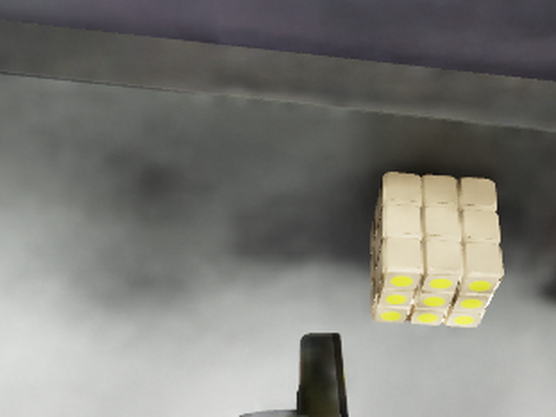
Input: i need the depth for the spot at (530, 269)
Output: Roughly 11 inches from the viewpoint.
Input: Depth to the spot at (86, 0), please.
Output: Somewhere near 9 inches.
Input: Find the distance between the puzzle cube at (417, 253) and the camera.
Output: Depth: 8 inches.
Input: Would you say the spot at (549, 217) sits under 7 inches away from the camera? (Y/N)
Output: N
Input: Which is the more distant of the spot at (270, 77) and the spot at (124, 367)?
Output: That would be the spot at (124, 367).
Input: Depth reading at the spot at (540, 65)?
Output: Looks like 9 inches.
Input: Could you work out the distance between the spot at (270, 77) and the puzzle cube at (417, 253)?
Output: Roughly 2 inches.
